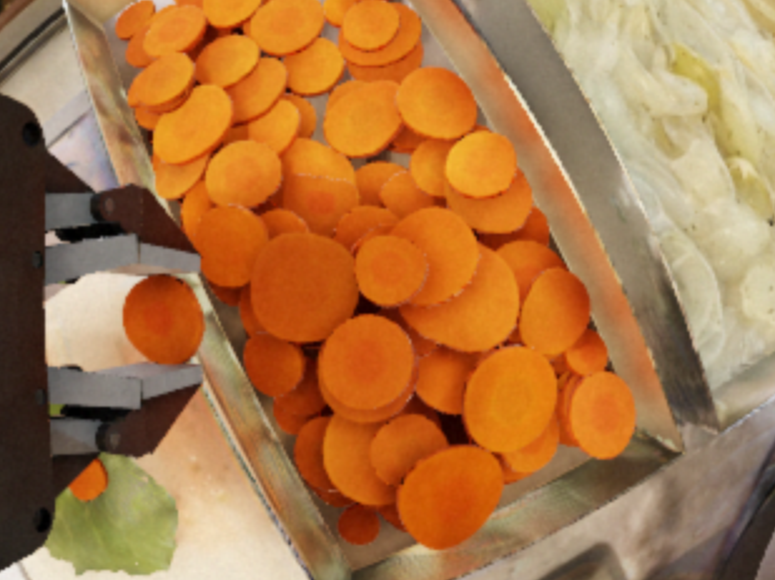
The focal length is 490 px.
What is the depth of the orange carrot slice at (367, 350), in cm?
19.1
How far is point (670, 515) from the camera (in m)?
0.219
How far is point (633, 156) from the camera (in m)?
0.200
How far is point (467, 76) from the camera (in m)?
0.208
